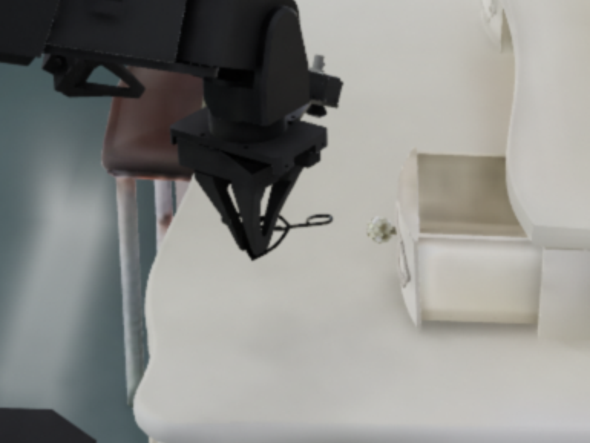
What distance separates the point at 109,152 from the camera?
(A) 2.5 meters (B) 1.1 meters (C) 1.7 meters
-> A
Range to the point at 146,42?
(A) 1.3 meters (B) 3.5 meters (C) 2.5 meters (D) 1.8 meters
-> A
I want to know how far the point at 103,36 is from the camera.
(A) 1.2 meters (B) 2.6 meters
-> A
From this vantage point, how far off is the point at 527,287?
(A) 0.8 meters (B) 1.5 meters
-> B
